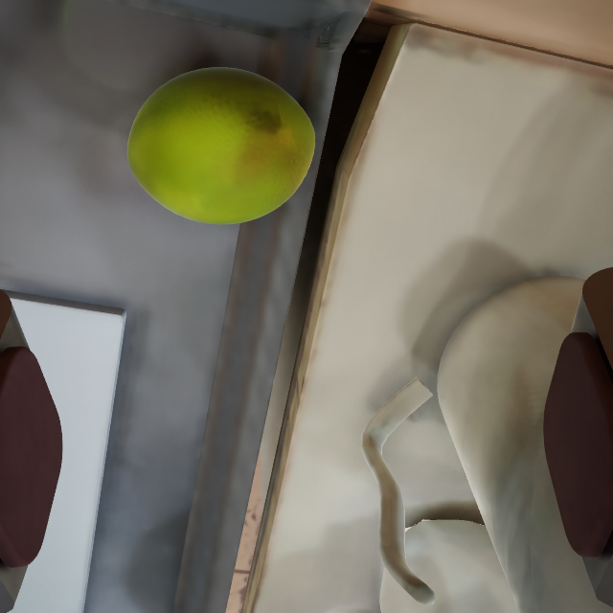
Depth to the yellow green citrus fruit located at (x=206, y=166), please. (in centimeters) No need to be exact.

approx. 24cm

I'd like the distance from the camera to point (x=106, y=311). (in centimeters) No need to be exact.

approx. 32cm

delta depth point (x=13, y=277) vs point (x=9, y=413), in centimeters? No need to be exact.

approx. 21cm

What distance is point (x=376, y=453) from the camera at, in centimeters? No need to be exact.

approx. 30cm

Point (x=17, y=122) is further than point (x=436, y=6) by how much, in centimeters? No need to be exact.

approx. 8cm

